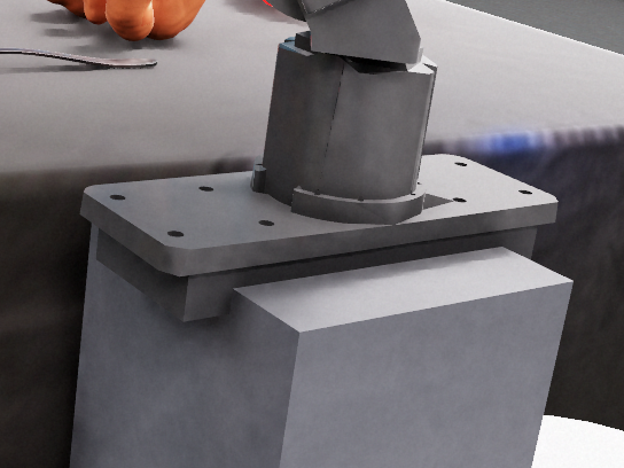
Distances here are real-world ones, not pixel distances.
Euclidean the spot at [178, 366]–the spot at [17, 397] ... 11.2 centimeters
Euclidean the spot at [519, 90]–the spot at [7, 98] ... 34.3 centimeters
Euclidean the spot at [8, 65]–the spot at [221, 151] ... 16.8 centimeters
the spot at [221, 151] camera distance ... 63.3 centimeters
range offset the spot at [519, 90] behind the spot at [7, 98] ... 18.9 centimeters
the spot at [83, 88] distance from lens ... 70.8 centimeters
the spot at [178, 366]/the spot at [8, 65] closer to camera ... the spot at [178, 366]
